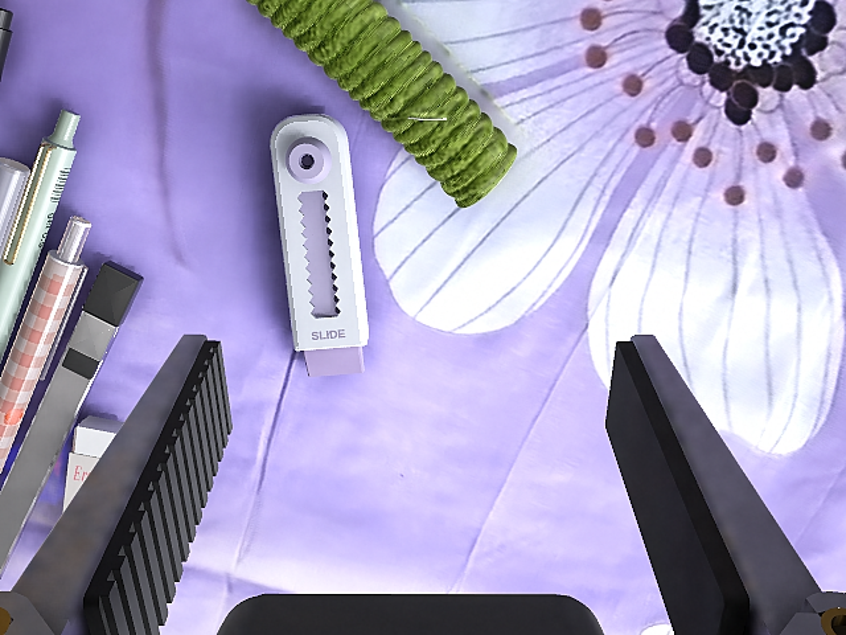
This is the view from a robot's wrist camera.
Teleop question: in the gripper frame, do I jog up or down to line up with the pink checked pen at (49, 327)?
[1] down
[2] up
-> 1
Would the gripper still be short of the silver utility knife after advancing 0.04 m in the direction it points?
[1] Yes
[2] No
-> 1
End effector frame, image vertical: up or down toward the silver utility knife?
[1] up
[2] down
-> 2
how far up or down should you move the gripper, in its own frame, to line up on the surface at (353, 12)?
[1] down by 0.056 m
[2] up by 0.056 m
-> 2
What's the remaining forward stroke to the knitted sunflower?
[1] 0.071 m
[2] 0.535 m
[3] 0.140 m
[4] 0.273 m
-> 1
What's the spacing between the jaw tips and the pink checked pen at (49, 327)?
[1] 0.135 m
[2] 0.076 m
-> 1
